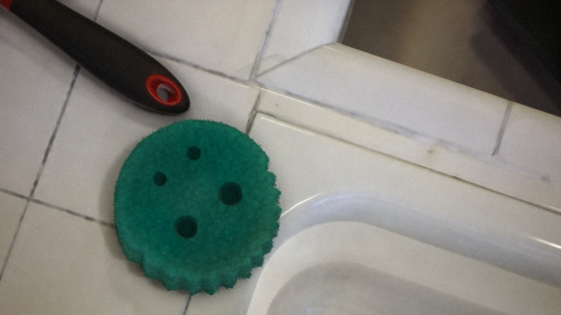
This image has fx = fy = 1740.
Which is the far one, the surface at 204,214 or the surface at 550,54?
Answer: the surface at 550,54
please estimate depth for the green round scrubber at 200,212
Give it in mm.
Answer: 1019 millimetres
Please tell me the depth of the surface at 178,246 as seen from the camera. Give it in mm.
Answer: 1015 millimetres
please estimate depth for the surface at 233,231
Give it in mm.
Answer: 1018 millimetres
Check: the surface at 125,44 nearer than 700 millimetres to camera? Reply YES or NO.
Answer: NO
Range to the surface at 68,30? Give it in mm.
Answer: 1051 millimetres
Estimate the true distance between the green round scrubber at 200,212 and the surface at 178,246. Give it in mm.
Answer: 24 millimetres
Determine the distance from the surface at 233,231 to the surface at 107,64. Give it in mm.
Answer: 130 millimetres
